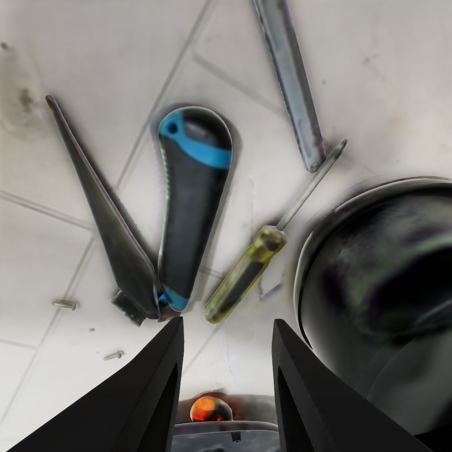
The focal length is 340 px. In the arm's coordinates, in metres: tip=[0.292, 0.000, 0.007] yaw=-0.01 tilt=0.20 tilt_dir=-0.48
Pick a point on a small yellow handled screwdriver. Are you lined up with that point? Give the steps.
Small yellow handled screwdriver: pixel (214, 307)
Spot straight below the gripper: (201, 199)
Error right in the picture ~ 0.008 m
Error up in the picture ~ -0.088 m
Picture right, in the arm's axes = (cos(yaw), sin(yaw)) = (cos(-0.01), sin(-0.01)) = (1.000, -0.010)
Picture up, in the arm's axes = (-sin(yaw), cos(yaw)) = (0.010, 1.000)
Move = error right * picture right + error up * picture up = 0.008 * (1.000, -0.010) + (-0.088) * (0.010, 1.000) = (0.007, -0.088) m
Goal = tip + move = (0.292, 0.000) + (0.007, -0.088) = (0.299, -0.088) m
Distance to move = sqrt(0.007**2 + (-0.088)**2) = 0.088 m
Lined up (within 0.02 m)? 0.088 >= 0.02, so no
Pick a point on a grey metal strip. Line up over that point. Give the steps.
Grey metal strip: pixel (301, 125)
Spot straight below the gripper: (201, 199)
Error right in the picture ~ 0.063 m
Error up in the picture ~ 0.039 m
Picture right, in the arm's axes = (cos(yaw), sin(yaw)) = (cos(-0.01), sin(-0.01)) = (1.000, -0.010)
Picture up, in the arm's axes = (-sin(yaw), cos(yaw)) = (0.010, 1.000)
Move = error right * picture right + error up * picture up = 0.063 * (1.000, -0.010) + 0.039 * (0.010, 1.000) = (0.063, 0.038) m
Goal = tip + move = (0.292, 0.000) + (0.063, 0.038) = (0.355, 0.038) m
Distance to move = sqrt(0.063**2 + 0.038**2) = 0.074 m
Already lined up (within 0.02 m)? 0.074 >= 0.02, so no
